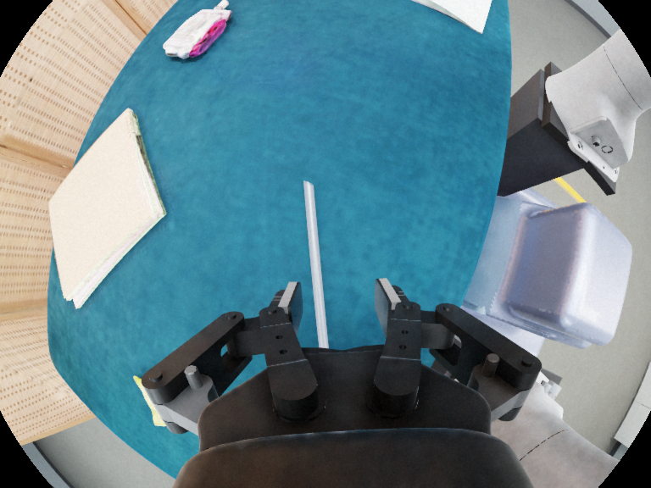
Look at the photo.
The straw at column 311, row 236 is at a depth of twenty-six centimetres.
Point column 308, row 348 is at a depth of nine centimetres.
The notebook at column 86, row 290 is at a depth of twenty-eight centimetres.
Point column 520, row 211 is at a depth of forty centimetres.
